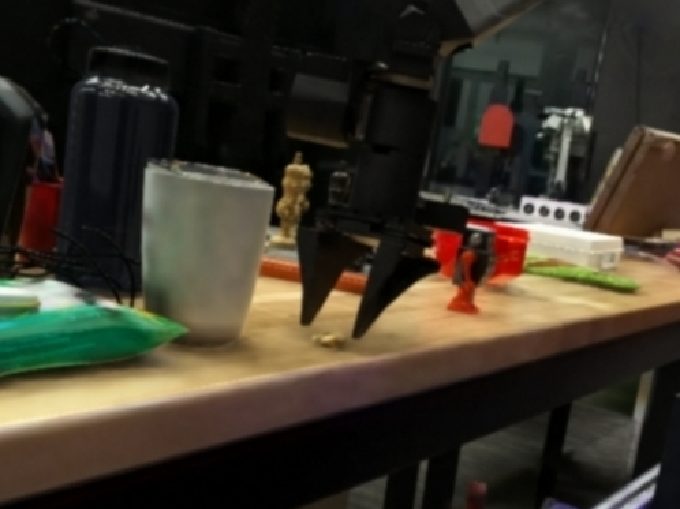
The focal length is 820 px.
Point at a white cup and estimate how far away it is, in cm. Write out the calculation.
Position in the image: (205, 205)
Edges: (142, 247), (260, 264)
Size in the image = sqrt((260 - 142)**2 + (264 - 247)**2) = 119 px
Actual size ~ 8.6 cm
Depth = focal length * actual size / size in the image = 820 * 8.6 / 119 = 59.3 cm
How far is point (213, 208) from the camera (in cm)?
56.2
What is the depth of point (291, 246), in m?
1.058
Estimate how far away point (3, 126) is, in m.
0.608
